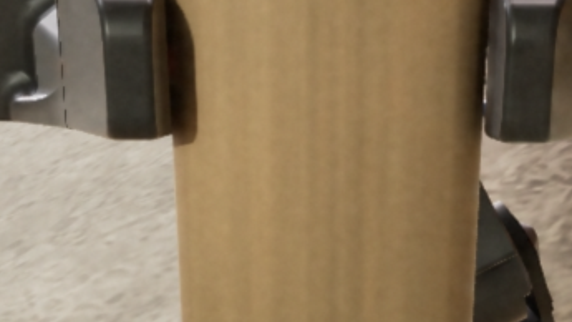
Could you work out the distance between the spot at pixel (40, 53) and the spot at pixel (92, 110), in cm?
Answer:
approximately 4.9 centimeters
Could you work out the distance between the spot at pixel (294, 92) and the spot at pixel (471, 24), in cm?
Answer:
approximately 1.5 centimeters
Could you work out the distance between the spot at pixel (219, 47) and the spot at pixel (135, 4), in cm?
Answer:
approximately 0.8 centimeters
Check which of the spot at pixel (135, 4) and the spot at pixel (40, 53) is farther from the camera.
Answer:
the spot at pixel (40, 53)
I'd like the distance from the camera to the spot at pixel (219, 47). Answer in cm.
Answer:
approximately 12.2 centimeters
